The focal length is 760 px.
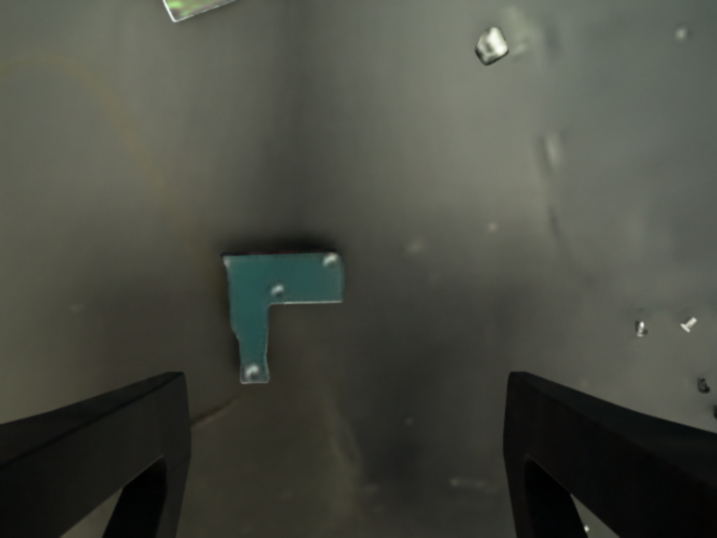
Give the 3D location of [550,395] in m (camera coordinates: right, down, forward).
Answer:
(0.023, 0.015, 0.093)

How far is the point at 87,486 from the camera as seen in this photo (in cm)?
7.8

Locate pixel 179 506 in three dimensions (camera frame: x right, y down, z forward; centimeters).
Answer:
(-2.6, 3.5, 11.2)

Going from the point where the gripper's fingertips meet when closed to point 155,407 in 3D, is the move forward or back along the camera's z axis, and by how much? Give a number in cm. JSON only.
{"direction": "back", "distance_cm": 2.0}

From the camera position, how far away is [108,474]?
0.274ft

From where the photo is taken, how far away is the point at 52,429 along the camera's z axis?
0.074m

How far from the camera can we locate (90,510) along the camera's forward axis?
0.258ft

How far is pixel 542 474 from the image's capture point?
0.105 metres

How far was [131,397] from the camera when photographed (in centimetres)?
9.2

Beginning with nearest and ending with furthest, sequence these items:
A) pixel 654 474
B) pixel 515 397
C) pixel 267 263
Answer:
1. pixel 654 474
2. pixel 515 397
3. pixel 267 263

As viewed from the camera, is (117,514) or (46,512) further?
(117,514)

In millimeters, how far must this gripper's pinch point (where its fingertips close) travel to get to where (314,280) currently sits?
42

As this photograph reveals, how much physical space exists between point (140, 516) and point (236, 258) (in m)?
0.062

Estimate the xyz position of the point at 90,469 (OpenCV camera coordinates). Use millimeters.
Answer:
(-27, 21, 78)

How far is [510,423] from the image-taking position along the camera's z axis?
11.5cm

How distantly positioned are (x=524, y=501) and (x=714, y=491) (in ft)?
0.174

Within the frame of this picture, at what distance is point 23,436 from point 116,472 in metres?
0.017

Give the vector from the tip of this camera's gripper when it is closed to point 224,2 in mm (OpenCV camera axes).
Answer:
(-22, -70, 19)

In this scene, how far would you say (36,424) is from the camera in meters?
0.076

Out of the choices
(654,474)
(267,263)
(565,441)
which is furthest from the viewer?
(267,263)

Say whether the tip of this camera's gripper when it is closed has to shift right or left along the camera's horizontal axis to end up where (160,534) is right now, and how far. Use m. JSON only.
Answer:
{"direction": "left", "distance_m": 0.025}

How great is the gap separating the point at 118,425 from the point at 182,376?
0.092 ft

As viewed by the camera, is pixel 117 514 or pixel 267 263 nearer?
pixel 117 514

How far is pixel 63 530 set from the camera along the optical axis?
0.072 metres

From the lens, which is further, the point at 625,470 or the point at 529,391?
the point at 529,391

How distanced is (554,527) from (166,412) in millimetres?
54

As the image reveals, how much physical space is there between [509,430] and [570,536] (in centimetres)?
2.0
